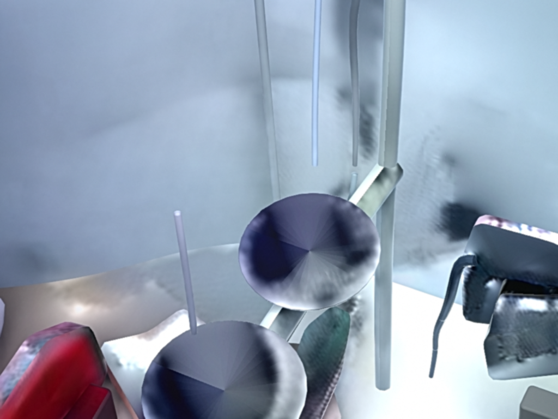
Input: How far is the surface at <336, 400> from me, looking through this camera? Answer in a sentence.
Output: The camera sees the surface at <336, 400> at a depth of 1358 mm.
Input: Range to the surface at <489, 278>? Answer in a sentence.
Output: The camera is separated from the surface at <489, 278> by 1160 mm.
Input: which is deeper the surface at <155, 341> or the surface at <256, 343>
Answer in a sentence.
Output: Of the surface at <155, 341> and the surface at <256, 343>, the one farther from the camera is the surface at <155, 341>.
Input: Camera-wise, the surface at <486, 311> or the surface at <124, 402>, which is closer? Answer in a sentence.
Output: Of the two, the surface at <486, 311> and the surface at <124, 402>, the one nearest the camera is the surface at <486, 311>.
